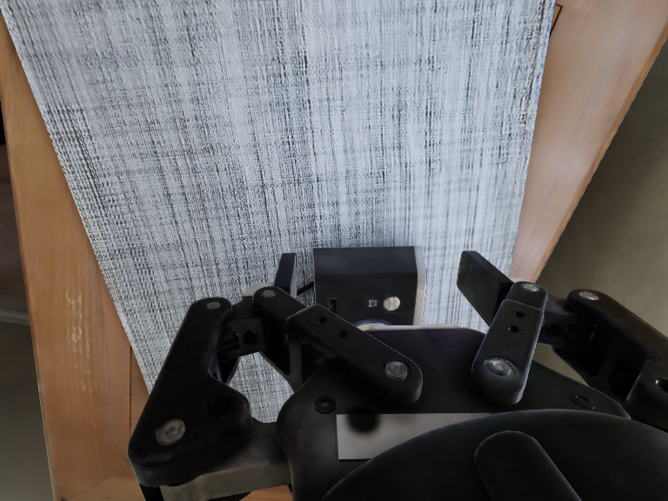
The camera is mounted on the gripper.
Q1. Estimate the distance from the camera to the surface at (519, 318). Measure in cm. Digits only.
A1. 9.4

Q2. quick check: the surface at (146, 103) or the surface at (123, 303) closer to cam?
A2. surface at (146, 103)

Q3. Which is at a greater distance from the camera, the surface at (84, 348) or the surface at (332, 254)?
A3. surface at (84, 348)

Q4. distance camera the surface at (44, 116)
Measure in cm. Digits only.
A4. 20.1

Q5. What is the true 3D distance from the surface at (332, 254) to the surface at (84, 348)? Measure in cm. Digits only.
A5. 23.8

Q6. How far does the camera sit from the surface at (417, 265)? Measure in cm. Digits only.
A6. 20.5

